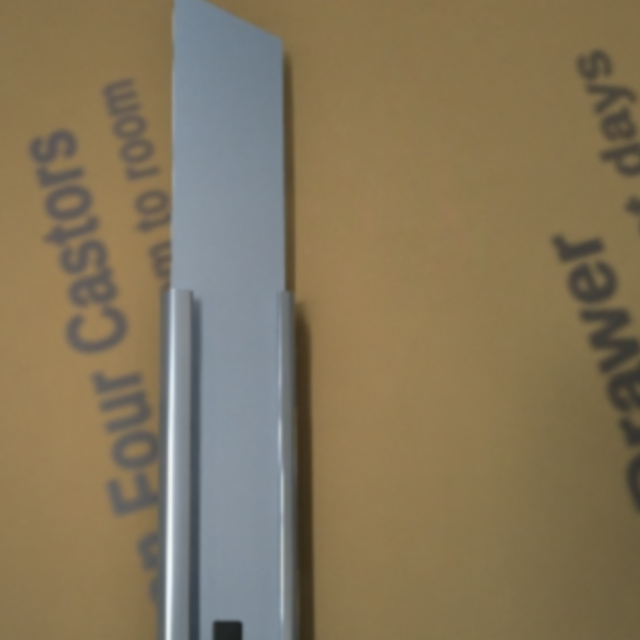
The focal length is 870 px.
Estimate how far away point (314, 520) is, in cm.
12.1
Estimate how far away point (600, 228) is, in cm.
12.7
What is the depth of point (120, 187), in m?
0.13
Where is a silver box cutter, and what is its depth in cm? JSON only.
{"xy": [253, 472], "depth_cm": 11.9}
